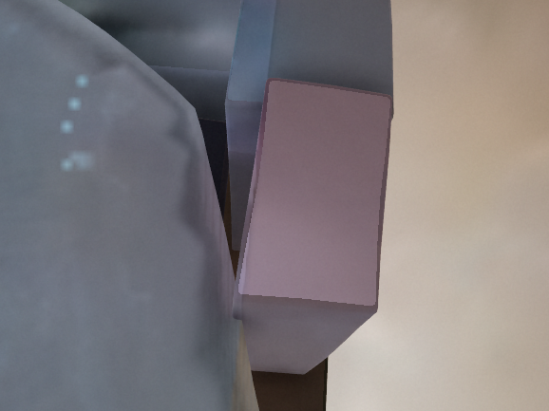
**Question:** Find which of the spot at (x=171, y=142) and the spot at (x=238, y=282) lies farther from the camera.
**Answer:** spot at (x=171, y=142)

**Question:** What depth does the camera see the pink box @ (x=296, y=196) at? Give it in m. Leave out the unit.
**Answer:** 0.128

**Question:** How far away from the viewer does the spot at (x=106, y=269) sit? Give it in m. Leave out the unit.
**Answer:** 0.133

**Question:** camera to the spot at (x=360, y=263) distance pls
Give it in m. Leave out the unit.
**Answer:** 0.126

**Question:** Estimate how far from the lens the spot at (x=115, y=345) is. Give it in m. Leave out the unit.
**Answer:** 0.127

